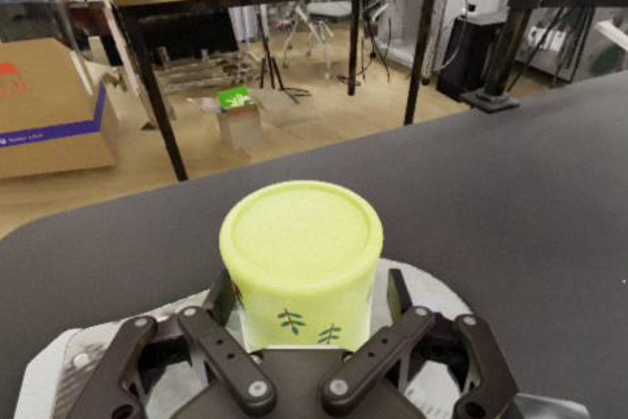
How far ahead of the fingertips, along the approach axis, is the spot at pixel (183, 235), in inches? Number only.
4.9
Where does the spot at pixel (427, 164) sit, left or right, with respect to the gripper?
right
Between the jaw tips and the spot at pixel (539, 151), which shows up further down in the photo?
the jaw tips
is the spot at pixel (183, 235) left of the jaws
yes
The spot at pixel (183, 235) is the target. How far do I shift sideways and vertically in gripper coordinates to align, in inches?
5.1 left / 1.4 down
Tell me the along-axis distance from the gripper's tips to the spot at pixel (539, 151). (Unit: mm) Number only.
283
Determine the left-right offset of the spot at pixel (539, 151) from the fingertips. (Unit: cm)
29.9 right
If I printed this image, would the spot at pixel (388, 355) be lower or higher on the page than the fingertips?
lower
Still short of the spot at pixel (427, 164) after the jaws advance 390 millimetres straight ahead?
no
